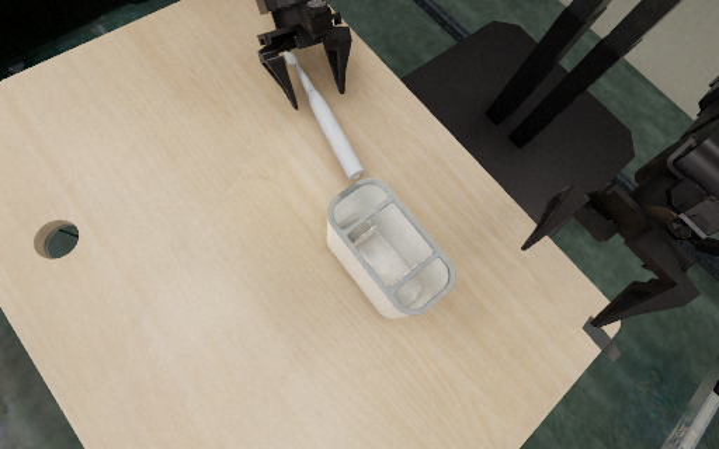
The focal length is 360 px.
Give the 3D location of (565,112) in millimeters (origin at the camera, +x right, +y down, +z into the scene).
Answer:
(617, -335, 1065)

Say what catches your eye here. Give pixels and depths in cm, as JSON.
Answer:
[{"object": "white electric toothbrush", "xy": [340, 145], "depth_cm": 49.6}, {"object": "white toothbrush holder", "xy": [416, 281], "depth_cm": 47.2}]

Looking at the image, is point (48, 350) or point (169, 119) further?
point (169, 119)

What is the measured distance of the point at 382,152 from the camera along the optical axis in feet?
1.731

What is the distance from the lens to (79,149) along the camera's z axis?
474 mm

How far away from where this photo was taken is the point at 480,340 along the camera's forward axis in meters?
0.461

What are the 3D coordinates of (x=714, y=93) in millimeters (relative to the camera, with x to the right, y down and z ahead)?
(461, -171, 462)

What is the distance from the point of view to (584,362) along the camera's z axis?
46.8cm

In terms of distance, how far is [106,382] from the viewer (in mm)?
397

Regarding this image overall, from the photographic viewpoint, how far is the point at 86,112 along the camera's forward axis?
19.33 inches

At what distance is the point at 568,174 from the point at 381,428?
35.21 inches

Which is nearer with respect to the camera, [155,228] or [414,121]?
[155,228]

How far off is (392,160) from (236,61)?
28.5 centimetres

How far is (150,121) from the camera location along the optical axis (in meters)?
0.499

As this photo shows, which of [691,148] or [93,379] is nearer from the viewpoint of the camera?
[691,148]

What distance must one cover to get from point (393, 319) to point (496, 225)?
0.669 ft

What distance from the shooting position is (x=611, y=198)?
1.179ft

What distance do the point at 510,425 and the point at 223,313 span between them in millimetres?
376
